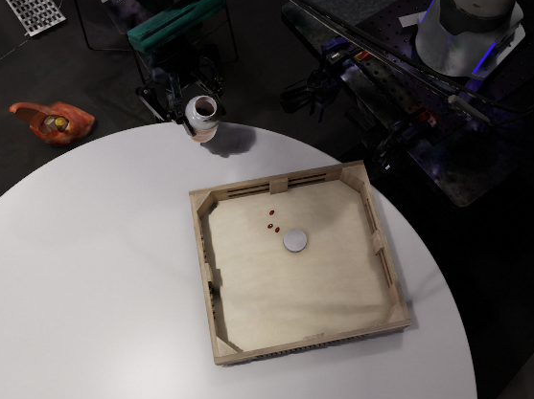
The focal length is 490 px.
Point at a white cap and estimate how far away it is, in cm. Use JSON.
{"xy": [298, 240], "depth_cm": 82.7}
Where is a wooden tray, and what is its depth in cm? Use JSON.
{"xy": [236, 241], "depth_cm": 83.9}
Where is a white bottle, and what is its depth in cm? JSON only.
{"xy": [204, 111], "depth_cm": 81.0}
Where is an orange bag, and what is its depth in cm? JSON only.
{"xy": [83, 122], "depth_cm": 205.8}
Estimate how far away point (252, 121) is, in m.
2.146
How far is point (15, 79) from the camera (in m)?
2.223
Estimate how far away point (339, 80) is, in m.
1.010
